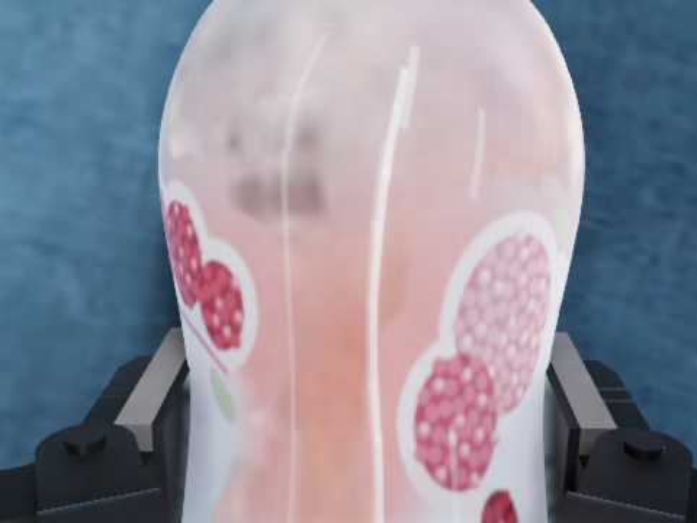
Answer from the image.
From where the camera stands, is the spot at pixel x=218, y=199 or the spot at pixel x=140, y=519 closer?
the spot at pixel x=140, y=519
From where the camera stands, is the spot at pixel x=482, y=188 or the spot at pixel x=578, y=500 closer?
the spot at pixel x=578, y=500
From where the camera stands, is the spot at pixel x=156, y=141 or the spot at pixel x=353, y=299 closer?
the spot at pixel x=353, y=299
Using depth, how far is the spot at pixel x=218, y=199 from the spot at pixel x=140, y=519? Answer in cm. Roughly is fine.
5 centimetres
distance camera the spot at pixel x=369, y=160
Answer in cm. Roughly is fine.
11 centimetres
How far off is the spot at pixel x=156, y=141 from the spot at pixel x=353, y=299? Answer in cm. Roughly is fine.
8 centimetres
